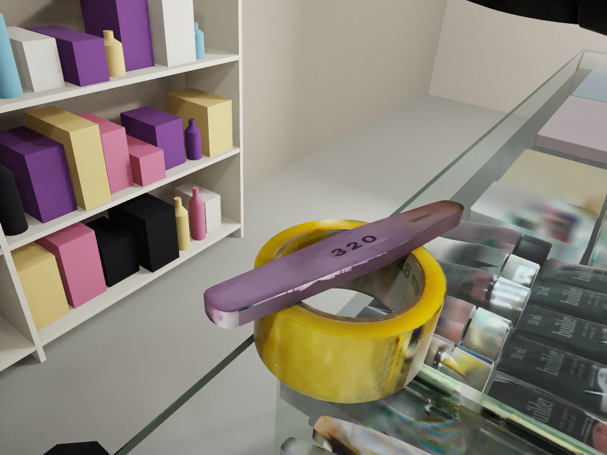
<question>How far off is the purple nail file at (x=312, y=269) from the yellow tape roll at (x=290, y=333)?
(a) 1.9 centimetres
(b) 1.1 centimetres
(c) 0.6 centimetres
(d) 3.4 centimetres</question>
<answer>(d)</answer>
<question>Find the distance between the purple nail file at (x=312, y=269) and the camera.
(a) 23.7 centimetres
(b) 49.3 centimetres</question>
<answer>(a)</answer>
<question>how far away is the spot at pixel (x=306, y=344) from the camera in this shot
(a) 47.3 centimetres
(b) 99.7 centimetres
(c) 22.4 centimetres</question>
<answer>(c)</answer>
